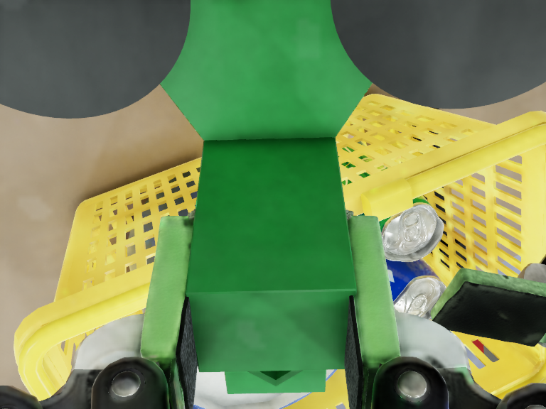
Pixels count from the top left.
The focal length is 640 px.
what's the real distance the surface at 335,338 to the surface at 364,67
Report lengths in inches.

~2.3 inches.

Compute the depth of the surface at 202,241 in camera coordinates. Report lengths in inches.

~5.0 inches.

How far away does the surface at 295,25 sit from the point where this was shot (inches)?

~5.3 inches.

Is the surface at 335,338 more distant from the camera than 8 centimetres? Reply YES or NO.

YES.

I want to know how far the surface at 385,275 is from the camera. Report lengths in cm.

~12.2 centimetres.

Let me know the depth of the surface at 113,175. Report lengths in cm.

~50.8 centimetres.

